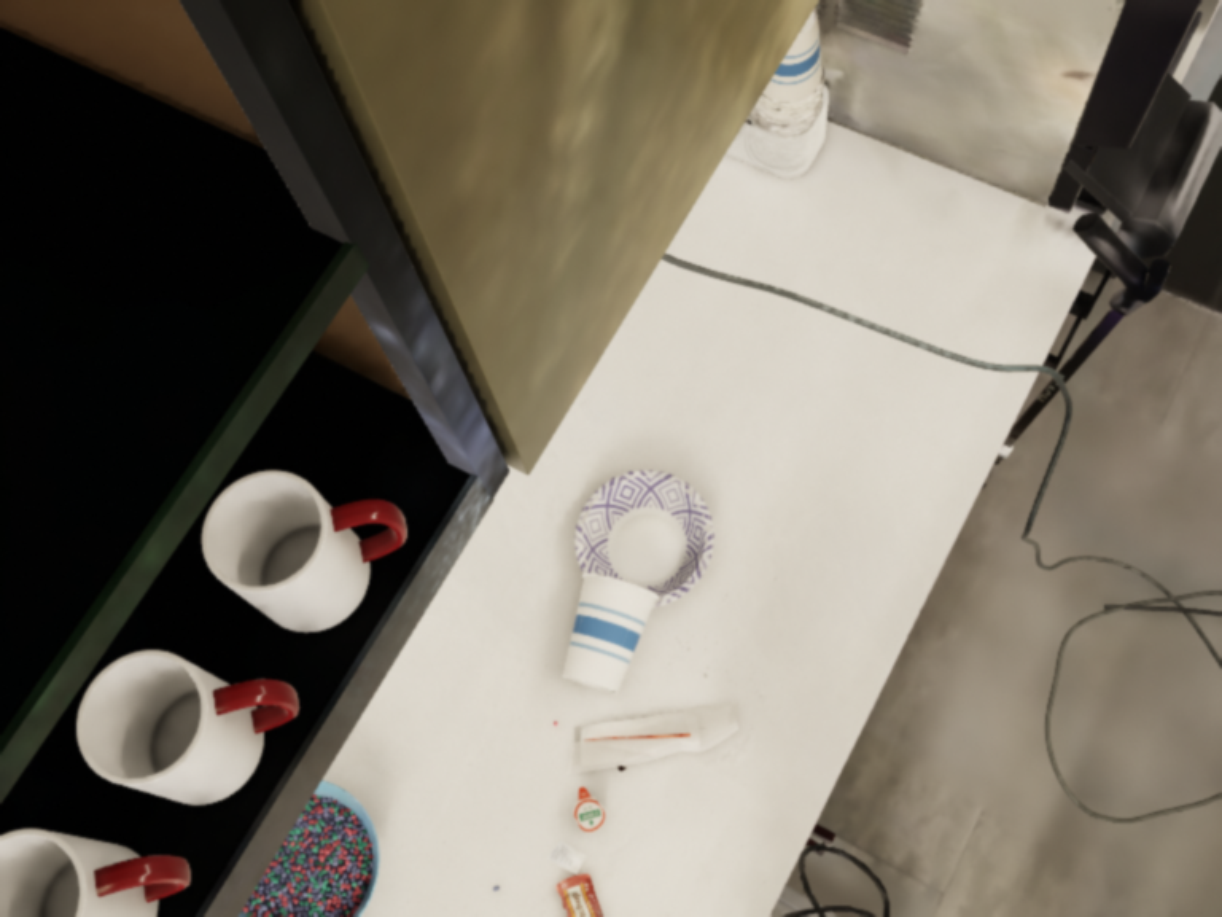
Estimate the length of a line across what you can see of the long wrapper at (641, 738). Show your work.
Actual size ≈ 18.2 cm
Edge pixels: (571, 750), (736, 723)
Size in the image = √((736 − 571)² + (750 − 723)²) = 167 px
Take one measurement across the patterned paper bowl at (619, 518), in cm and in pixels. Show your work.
Actual size ≈ 15.5 cm
Edge pixels: (587, 503), (707, 563)
Size in the image = √((707 − 587)² + (563 − 503)²) = 134 px
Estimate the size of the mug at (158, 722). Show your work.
Actual size ≈ 11.3 cm
Edge pixels: (81, 702), (262, 750)
Size in the image = √((262 − 81)² + (750 − 702)²) = 187 px
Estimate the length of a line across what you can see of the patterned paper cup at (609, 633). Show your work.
Actual size ≈ 7.3 cm
Edge pixels: (574, 622), (637, 643)
Size in the image = √((637 − 574)² + (643 − 622)²) = 66 px
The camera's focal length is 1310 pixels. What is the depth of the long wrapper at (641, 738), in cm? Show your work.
Depth = focal length × actual size ÷ size in the image = 1310 × 18.2 ÷ 167 = 142.8 cm
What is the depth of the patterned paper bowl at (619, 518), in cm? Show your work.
Depth = focal length × actual size ÷ size in the image = 1310 × 15.5 ÷ 134 = 151.5 cm
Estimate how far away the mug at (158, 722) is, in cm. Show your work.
Depth = focal length × actual size ÷ size in the image = 1310 × 11.3 ÷ 187 = 79.2 cm
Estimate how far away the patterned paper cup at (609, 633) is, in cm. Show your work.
Depth = focal length × actual size ÷ size in the image = 1310 × 7.3 ÷ 66 = 144.9 cm
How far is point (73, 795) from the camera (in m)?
0.799
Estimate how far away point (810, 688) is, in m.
1.435
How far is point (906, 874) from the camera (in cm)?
216.8
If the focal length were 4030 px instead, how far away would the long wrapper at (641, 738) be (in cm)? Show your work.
Depth = focal length × actual size ÷ size in the image = 4030 × 18.2 ÷ 167 = 439.2 cm
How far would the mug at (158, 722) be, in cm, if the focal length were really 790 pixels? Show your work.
Depth = focal length × actual size ÷ size in the image = 790 × 11.3 ÷ 187 = 47.7 cm
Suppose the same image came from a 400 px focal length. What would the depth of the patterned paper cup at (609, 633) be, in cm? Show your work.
Depth = focal length × actual size ÷ size in the image = 400 × 7.3 ÷ 66 = 44.2 cm
